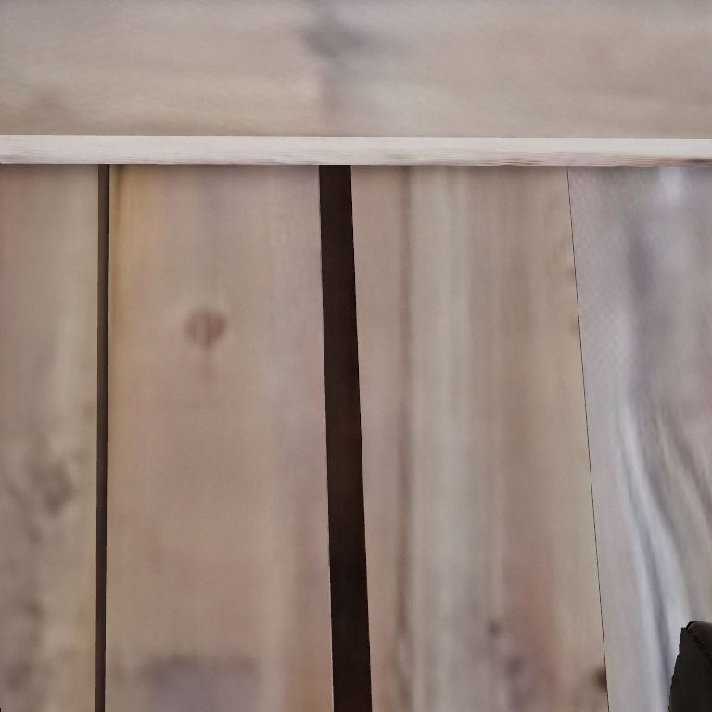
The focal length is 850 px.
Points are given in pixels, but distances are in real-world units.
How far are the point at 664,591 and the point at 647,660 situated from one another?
1.7cm

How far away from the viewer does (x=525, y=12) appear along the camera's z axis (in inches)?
8.06

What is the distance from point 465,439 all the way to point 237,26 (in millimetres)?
114

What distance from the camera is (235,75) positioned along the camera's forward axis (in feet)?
0.658

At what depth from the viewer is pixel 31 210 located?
0.220 metres

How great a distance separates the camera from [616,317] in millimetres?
214

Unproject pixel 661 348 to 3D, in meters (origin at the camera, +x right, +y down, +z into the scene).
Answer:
(0.077, -0.002, 0.213)

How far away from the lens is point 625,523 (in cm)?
20.7

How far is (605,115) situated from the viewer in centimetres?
20.2

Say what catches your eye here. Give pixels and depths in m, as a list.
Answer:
- bundle slat (503, 307): 0.214 m

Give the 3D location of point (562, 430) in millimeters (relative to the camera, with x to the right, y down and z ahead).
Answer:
(51, 19, 210)

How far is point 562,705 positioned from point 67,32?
0.198m

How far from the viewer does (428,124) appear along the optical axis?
7.88 inches

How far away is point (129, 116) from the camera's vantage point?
0.199 m

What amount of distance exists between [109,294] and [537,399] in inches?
4.38
